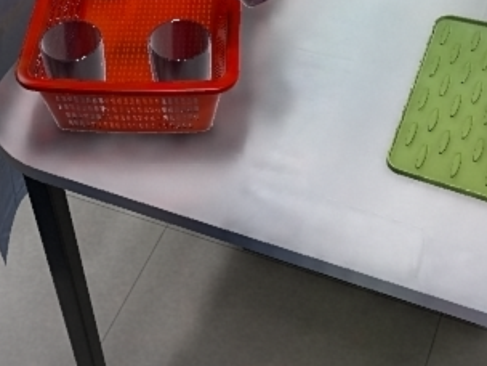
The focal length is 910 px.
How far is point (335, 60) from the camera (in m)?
1.226
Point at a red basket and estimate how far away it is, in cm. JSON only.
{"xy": [135, 15], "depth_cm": 131.2}
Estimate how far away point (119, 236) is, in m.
1.989
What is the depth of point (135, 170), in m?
1.123
